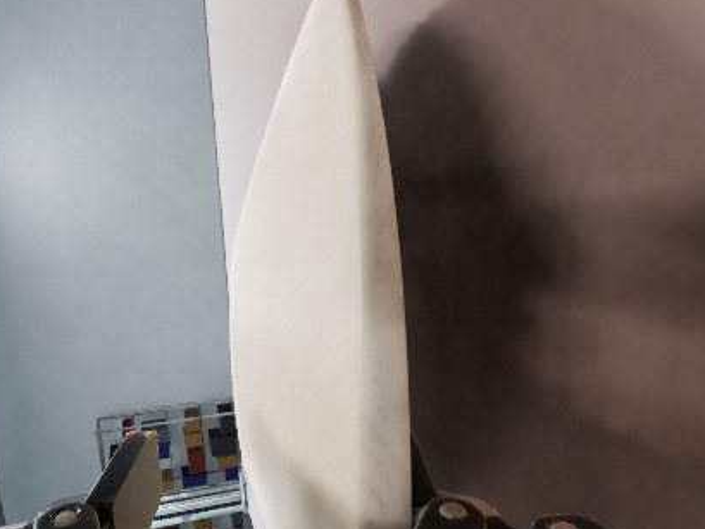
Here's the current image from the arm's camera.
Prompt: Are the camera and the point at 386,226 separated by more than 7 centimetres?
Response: Yep

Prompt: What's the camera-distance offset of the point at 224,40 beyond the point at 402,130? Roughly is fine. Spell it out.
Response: Forty-nine centimetres

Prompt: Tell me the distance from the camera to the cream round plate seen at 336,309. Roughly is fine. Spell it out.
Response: Twelve centimetres

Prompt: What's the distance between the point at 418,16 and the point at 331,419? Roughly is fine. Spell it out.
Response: Twenty-one centimetres

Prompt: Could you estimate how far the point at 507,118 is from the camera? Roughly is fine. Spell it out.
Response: Twenty-two centimetres

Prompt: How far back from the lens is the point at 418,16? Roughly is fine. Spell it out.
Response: Twenty-seven centimetres

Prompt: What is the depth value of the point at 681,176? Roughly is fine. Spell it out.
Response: Fifteen centimetres

